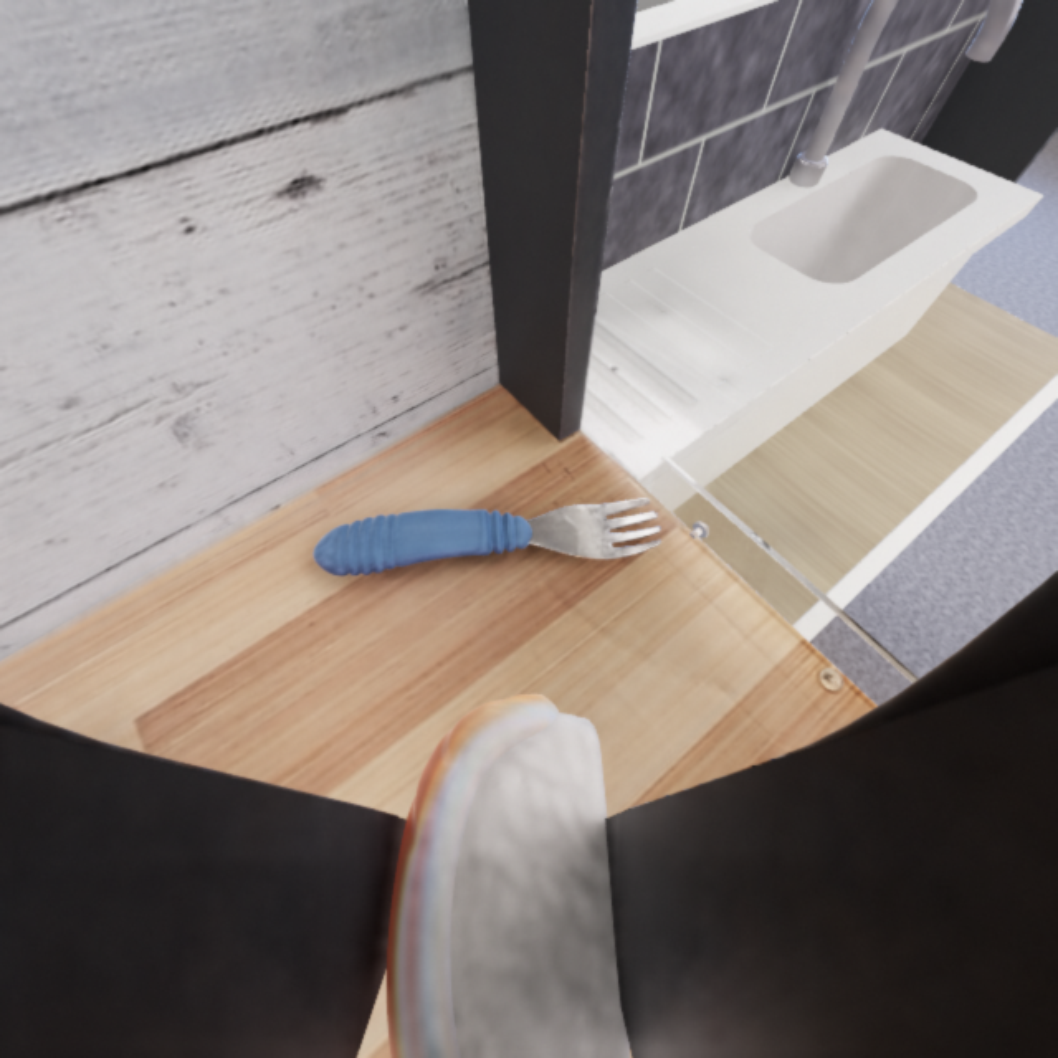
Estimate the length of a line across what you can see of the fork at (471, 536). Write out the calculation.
Physical size: about 12.2 cm
Endpoints: (314, 547), (627, 527)
Size in the image = sqrt((627 - 314)^2 + (547 - 527)^2) = 314 px
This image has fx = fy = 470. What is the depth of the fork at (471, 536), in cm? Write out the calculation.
Depth = focal length * physical size / size in the image = 470 * 12.2 / 314 = 18.3 cm
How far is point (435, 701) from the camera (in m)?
0.16
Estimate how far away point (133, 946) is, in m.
0.03
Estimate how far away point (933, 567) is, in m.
0.84
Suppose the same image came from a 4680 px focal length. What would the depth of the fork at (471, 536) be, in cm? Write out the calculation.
Depth = focal length * physical size / size in the image = 4680 * 12.2 / 314 = 181.8 cm
